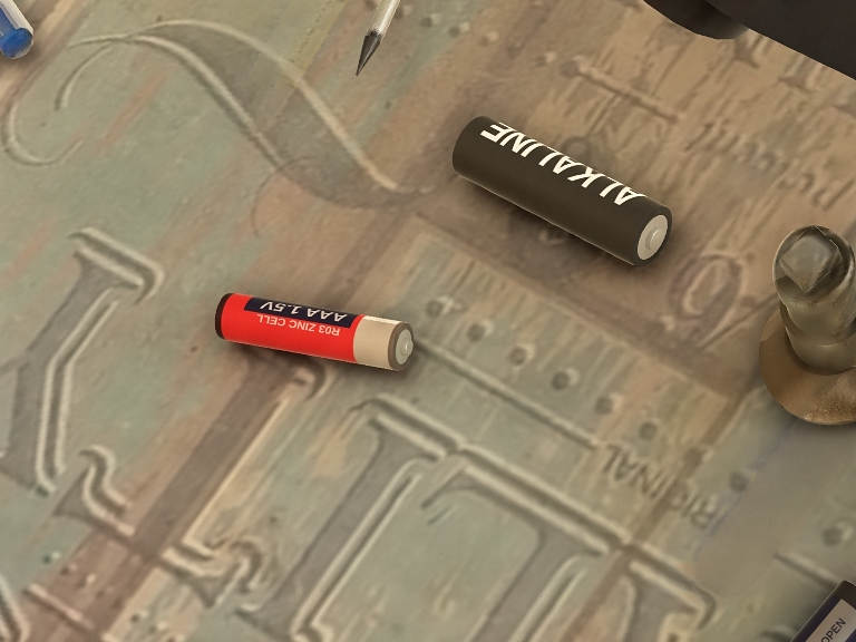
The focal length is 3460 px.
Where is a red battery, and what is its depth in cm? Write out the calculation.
Pixel: (383, 347)
Edges: (310, 355), (318, 307)
Apparent span = √((318 − 310)² + (355 − 307)²) = 49 px
Physical span ≈ 1.0 cm
Depth = focal length × physical span / apparent span = 3460 × 1.0 / 49 = 70.6 cm
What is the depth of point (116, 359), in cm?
75.3
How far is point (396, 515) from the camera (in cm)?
71.4
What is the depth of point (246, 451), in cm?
73.2
